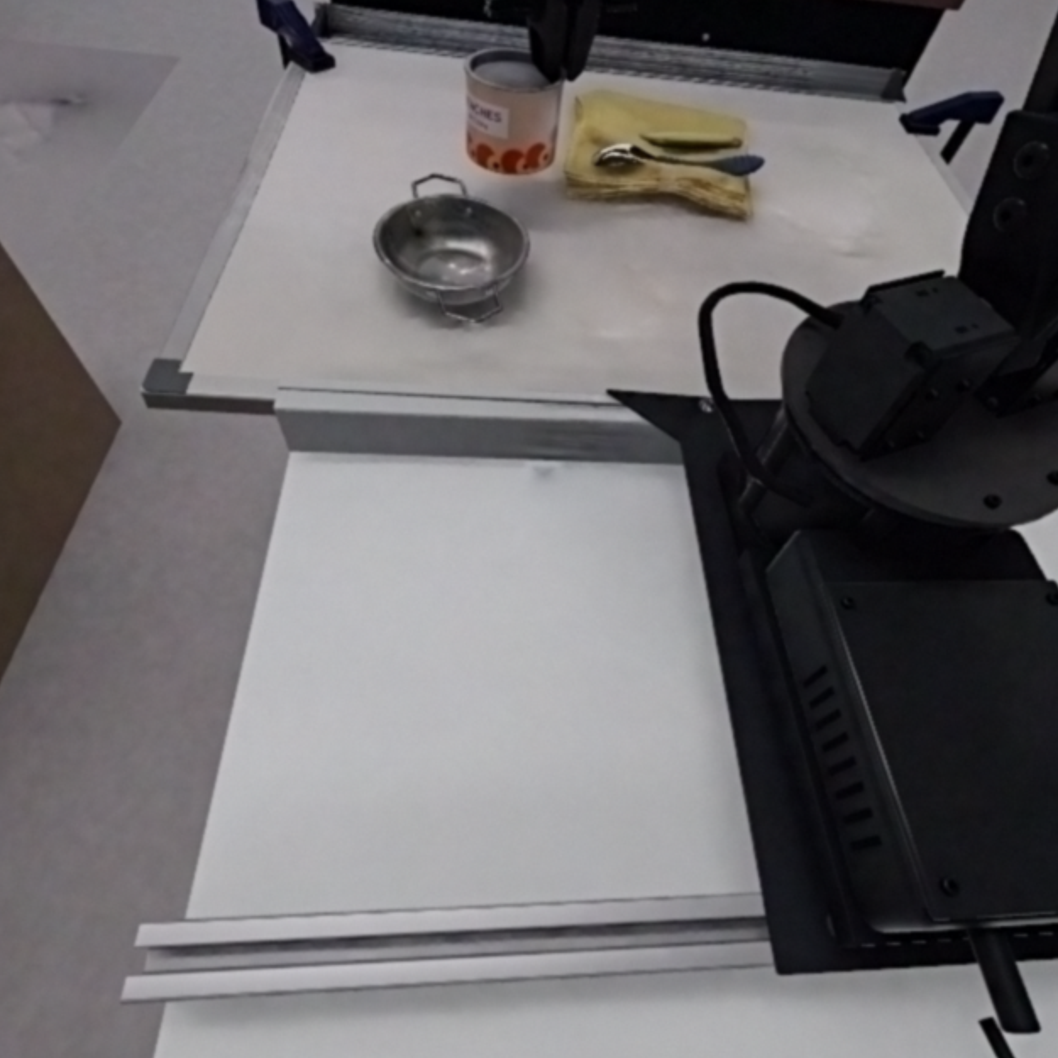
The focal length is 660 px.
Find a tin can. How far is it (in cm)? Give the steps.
Position in the image: (510, 85)
Edges: (515, 49), (515, 174)
Size in pixels = 174 − 49 = 125 px
Real size ≈ 8.4 cm
Distance from the camera = focal length × real size ÷ size in pixels = 660 × 8.4 ÷ 125 = 44.4 cm
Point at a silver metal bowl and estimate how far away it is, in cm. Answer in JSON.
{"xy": [408, 239], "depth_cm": 44.5}
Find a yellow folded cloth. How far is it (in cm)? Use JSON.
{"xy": [617, 110], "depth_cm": 56.8}
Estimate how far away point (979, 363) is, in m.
0.184
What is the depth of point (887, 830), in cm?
18.4
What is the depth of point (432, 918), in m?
0.210
